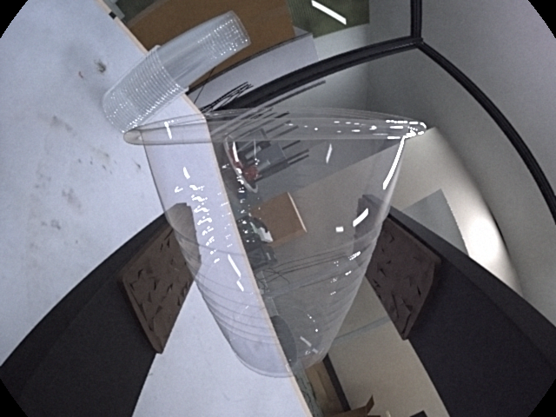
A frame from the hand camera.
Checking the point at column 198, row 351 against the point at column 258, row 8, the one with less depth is the point at column 198, row 351.
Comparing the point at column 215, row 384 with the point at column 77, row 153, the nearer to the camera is the point at column 77, row 153.
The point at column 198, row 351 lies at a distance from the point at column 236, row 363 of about 2.8 inches.
